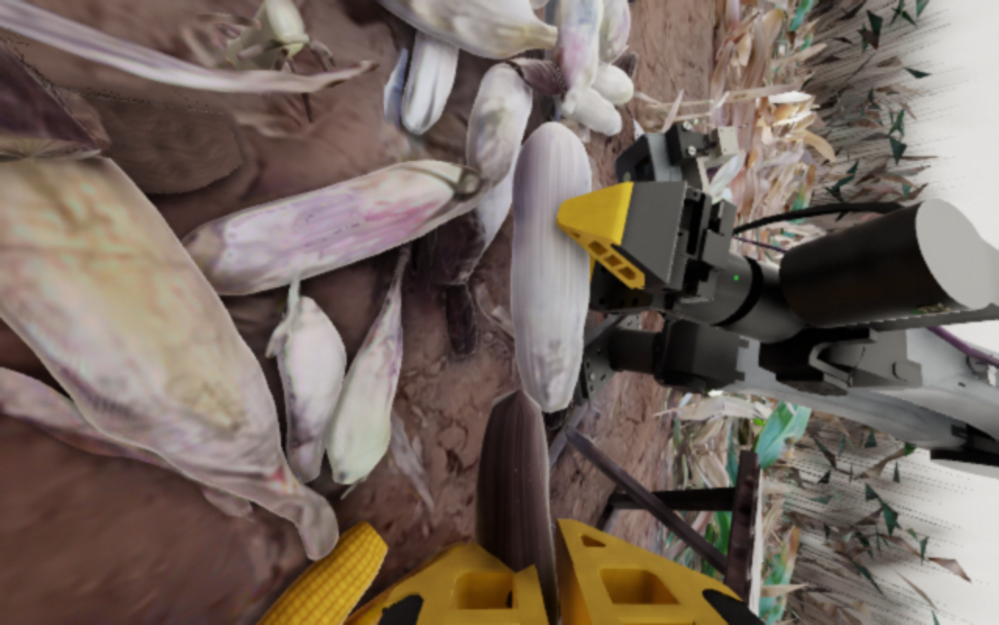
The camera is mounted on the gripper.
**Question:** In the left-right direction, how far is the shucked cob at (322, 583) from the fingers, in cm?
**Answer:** 14.5cm to the left

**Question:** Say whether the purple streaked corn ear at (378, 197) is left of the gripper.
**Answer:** yes

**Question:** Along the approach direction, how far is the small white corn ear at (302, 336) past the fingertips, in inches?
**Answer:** 5.3in

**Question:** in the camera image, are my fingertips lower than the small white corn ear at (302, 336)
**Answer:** yes

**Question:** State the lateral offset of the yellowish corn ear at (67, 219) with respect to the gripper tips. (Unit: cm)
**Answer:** 16.5cm to the left

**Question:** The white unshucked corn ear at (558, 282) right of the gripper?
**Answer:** yes

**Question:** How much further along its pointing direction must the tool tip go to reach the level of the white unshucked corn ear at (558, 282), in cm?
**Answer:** 11.5cm

